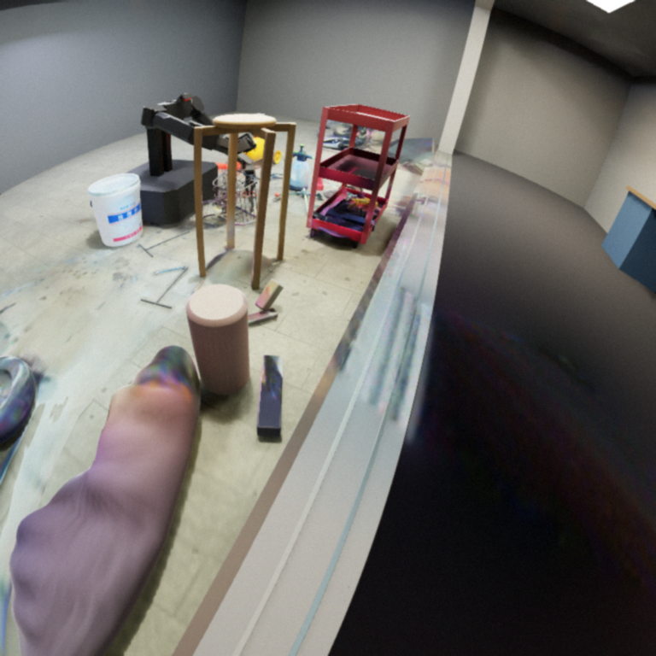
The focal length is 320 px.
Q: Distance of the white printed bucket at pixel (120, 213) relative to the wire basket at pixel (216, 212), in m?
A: 0.54m
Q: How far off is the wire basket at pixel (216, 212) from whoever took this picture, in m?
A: 1.67m
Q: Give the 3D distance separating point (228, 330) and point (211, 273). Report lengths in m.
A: 0.74m
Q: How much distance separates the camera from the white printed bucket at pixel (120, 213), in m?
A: 1.38m
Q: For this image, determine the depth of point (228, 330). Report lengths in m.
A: 0.80m
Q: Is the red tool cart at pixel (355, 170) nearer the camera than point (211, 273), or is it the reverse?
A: Point (211, 273)
